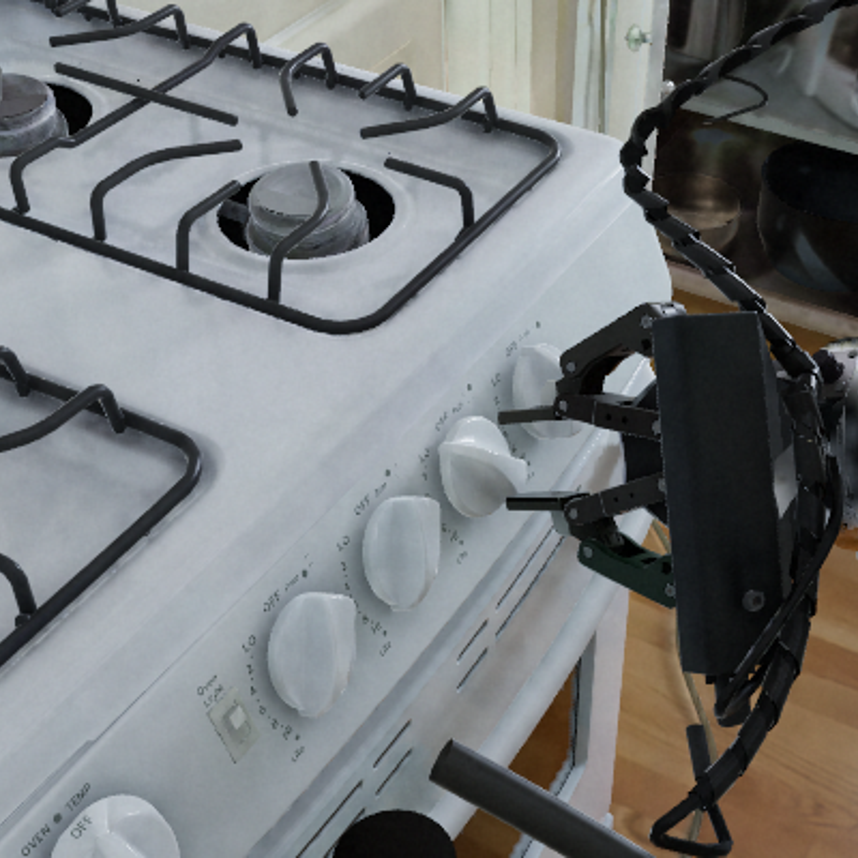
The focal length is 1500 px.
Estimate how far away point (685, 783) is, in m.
1.67
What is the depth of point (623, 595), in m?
1.10
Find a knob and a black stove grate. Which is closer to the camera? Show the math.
Knob: pixel (316, 627), depth ≈ 64.3 cm
Black stove grate: pixel (440, 262), depth ≈ 78.5 cm
Compare the depths: 64.3 < 78.5
Answer: knob
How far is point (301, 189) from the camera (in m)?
0.86
